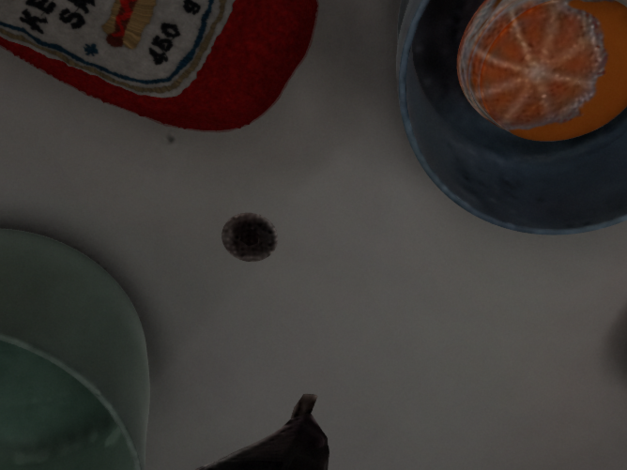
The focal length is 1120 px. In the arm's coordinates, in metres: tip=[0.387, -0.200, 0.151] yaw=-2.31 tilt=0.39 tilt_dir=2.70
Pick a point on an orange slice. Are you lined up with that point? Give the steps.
Orange slice: at (527, 65)
Going straight down, the gripper lands at: (419, 38)
Error right in the image: about 0.029 m
Error up in the image: about 0.005 m (measured in the arm's xy plane; from this camera angle, the point appears below the landing spot)
Image right, in the arm's axes = (cos(yaw), sin(yaw)) = (cos(-2.31), sin(-2.31)) = (-0.674, -0.739)
Image up, in the arm's axes = (-sin(yaw), cos(yaw)) = (0.739, -0.674)
Move = error right * image right + error up * image up = 0.029 * (-0.674, -0.739) + 0.005 * (0.739, -0.674) = (-0.016, -0.025) m
New position = tip + move = (0.387, -0.200) + (-0.016, -0.025) = (0.371, -0.225) m
Distance to move = sqrt((-0.016)^2 + (-0.025)^2) = 0.030 m
Lined up (within 0.02 m)? 0.030 >= 0.02, so no
